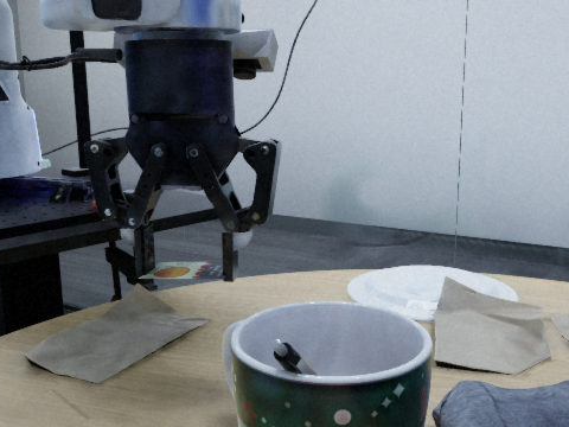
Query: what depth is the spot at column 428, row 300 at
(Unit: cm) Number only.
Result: 66.4
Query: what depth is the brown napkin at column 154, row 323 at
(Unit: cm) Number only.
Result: 63.8
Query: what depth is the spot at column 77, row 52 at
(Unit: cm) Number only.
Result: 46.2
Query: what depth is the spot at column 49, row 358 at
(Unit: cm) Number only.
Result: 55.3
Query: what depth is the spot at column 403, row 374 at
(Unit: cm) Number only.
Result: 33.5
